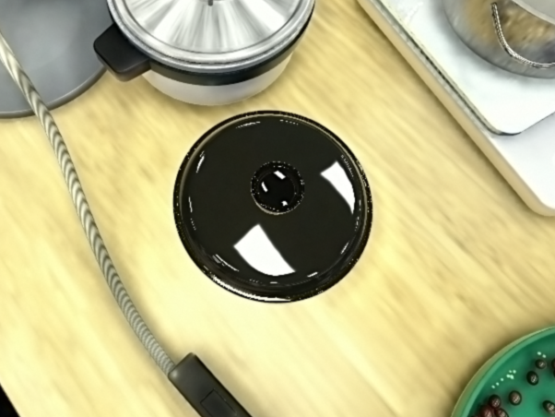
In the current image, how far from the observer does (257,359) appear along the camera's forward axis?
0.921 feet

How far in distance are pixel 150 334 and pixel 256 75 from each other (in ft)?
0.512

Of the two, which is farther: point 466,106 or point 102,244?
point 466,106

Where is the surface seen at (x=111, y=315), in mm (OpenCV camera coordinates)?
(-94, 60, 276)

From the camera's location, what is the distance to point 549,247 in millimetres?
320

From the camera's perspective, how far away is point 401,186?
1.046 ft

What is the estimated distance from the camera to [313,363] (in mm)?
284

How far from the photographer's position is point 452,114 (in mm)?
330

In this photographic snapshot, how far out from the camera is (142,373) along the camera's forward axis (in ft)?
0.887

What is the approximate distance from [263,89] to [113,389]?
0.661 feet

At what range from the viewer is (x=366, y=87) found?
33.5 centimetres

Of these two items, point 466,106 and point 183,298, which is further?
point 466,106

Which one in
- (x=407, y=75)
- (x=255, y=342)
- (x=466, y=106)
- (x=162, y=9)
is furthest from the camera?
(x=407, y=75)

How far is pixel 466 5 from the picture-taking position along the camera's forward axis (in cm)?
29.5

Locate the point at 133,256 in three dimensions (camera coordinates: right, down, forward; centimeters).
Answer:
(-8.5, 2.8, 28.5)

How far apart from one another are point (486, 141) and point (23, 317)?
29.2 cm

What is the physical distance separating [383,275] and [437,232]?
44 mm
